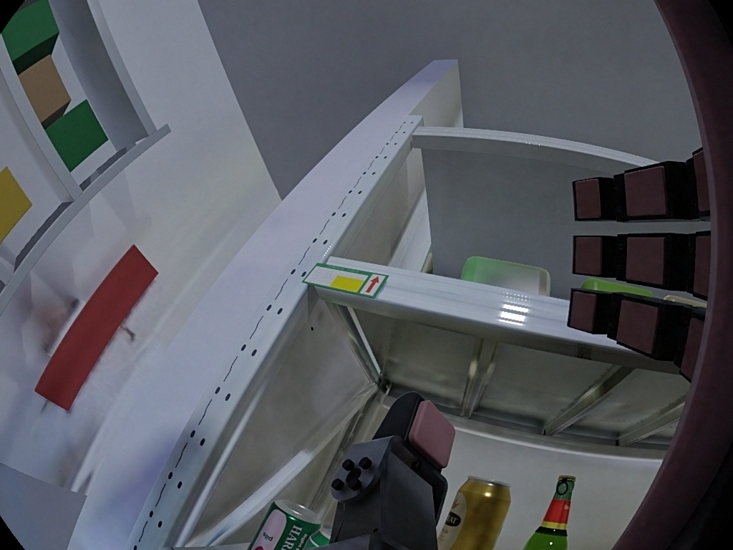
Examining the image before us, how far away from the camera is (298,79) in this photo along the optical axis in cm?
158.7

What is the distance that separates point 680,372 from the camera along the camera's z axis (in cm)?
7.6

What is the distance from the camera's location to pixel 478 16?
955mm

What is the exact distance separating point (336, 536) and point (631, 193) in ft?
0.644

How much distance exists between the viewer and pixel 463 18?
992mm

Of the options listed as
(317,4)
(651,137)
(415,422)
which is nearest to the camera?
(415,422)

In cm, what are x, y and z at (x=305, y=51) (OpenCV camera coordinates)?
(-35.9, -131.3, 141.2)

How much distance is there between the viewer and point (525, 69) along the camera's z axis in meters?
1.063

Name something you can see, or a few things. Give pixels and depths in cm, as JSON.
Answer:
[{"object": "green bottle", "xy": [542, 541], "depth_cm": 24.6}]

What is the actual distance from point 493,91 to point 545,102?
26.9 cm

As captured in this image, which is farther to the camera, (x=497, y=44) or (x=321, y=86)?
(x=321, y=86)

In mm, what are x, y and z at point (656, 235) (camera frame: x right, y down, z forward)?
(147, -20, 102)

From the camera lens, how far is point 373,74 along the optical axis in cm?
141.3

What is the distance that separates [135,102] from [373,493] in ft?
4.735

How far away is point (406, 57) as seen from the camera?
126.7 cm

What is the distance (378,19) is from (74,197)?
1.576 meters

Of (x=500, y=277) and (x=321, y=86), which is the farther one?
(x=321, y=86)

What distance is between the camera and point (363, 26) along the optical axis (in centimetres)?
119.4
